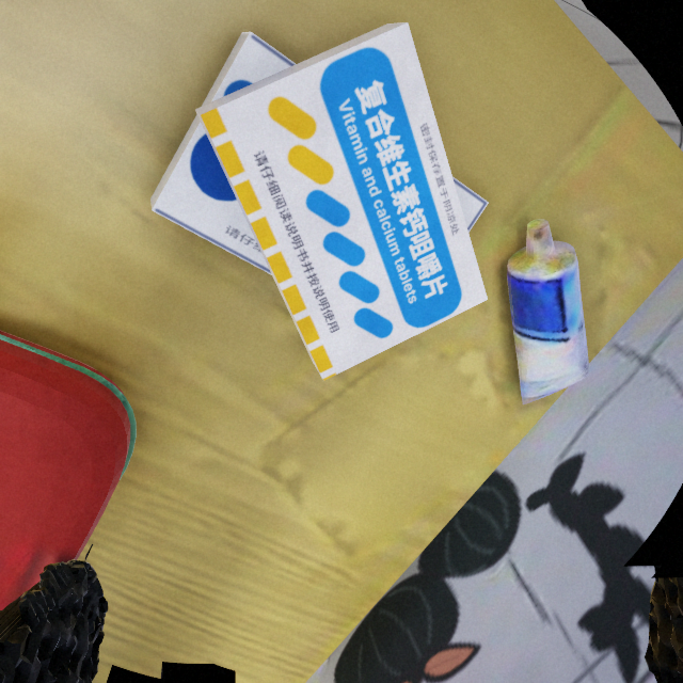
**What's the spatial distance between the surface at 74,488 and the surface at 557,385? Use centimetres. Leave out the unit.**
25.0

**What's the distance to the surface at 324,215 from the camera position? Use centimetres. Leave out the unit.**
25.6

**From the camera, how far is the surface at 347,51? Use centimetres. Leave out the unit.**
23.5

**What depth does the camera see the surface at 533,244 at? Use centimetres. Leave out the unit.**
31.4

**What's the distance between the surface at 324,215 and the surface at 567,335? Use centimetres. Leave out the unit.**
15.3

